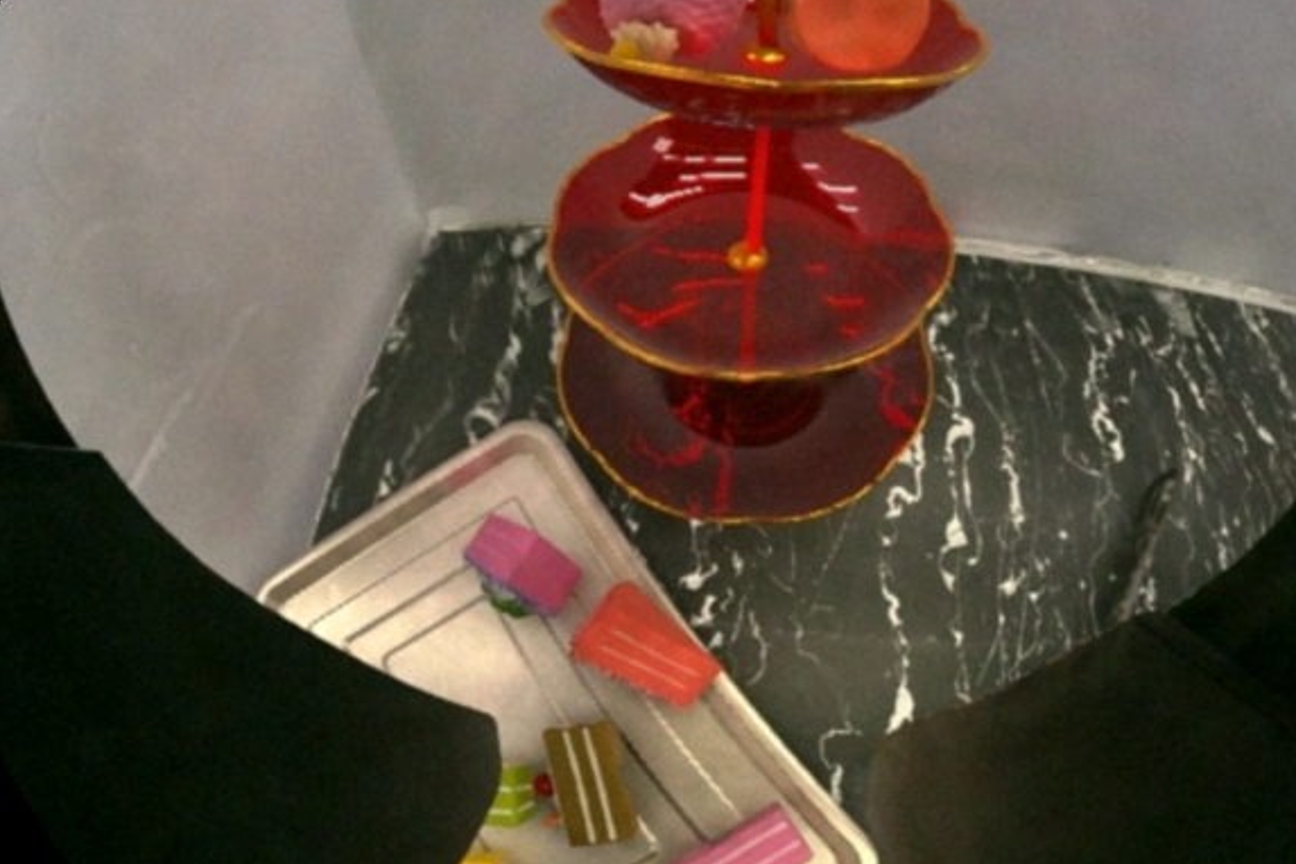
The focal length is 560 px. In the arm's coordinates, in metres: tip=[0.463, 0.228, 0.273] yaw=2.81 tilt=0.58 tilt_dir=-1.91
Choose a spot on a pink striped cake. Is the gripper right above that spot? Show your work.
Pink striped cake: at (767, 837)
Going straight down, the gripper lands at: (711, 708)
Error right in the picture: about 0.027 m
Error up in the picture: about -0.067 m
Picture right, in the arm's axes = (cos(yaw), sin(yaw)) = (cos(2.81), sin(2.81)) = (-0.946, 0.326)
Picture up, in the arm's axes = (-sin(yaw), cos(yaw)) = (-0.326, -0.946)
Move = error right * picture right + error up * picture up = 0.027 * (-0.946, 0.326) + (-0.067) * (-0.326, -0.946) = (-0.004, 0.072) m
Target = tip + move = (0.463, 0.228) + (-0.004, 0.072) = (0.459, 0.300) m
Distance to move = sqrt((-0.004)^2 + 0.072^2) = 0.072 m
Lined up (within 0.02 m)? 0.072 >= 0.02, so no
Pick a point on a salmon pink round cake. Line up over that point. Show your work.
Salmon pink round cake: at (844, 12)
Going straight down, the gripper lands at: (711, 708)
Error right in the picture: about 0.049 m
Error up in the picture: about 0.207 m
Picture right, in the arm's axes = (cos(yaw), sin(yaw)) = (cos(2.81), sin(2.81)) = (-0.946, 0.326)
Picture up, in the arm's axes = (-sin(yaw), cos(yaw)) = (-0.326, -0.946)
Move = error right * picture right + error up * picture up = 0.049 * (-0.946, 0.326) + 0.207 * (-0.326, -0.946) = (-0.114, -0.180) m
Target = tip + move = (0.463, 0.228) + (-0.114, -0.180) = (0.349, 0.048) m
Distance to move = sqrt((-0.114)^2 + (-0.180)^2) = 0.213 m
Lined up before moving (within 0.02 m)? 0.213 >= 0.02, so no
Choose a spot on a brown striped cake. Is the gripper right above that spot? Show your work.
Brown striped cake: at (607, 799)
Going straight down, the gripper lands at: (711, 708)
Error right in the picture: about -0.050 m
Error up in the picture: about -0.049 m
Picture right, in the arm's axes = (cos(yaw), sin(yaw)) = (cos(2.81), sin(2.81)) = (-0.946, 0.326)
Picture up, in the arm's axes = (-sin(yaw), cos(yaw)) = (-0.326, -0.946)
Move = error right * picture right + error up * picture up = -0.050 * (-0.946, 0.326) + (-0.049) * (-0.326, -0.946) = (0.063, 0.030) m
Target = tip + move = (0.463, 0.228) + (0.063, 0.030) = (0.526, 0.258) m
Distance to move = sqrt(0.063^2 + 0.030^2) = 0.070 m
Lined up (within 0.02 m)? 0.070 >= 0.02, so no
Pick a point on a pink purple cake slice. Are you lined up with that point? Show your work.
Pink purple cake slice: at (528, 573)
Going straight down, the gripper lands at: (711, 708)
Error right in the picture: about -0.092 m
Error up in the picture: about 0.064 m
Picture right, in the arm's axes = (cos(yaw), sin(yaw)) = (cos(2.81), sin(2.81)) = (-0.946, 0.326)
Picture up, in the arm's axes = (-sin(yaw), cos(yaw)) = (-0.326, -0.946)
Move = error right * picture right + error up * picture up = -0.092 * (-0.946, 0.326) + 0.064 * (-0.326, -0.946) = (0.066, -0.091) m
Target = tip + move = (0.463, 0.228) + (0.066, -0.091) = (0.529, 0.137) m
Distance to move = sqrt(0.066^2 + (-0.091)^2) = 0.112 m
Lined up (within 0.02 m)? 0.112 >= 0.02, so no
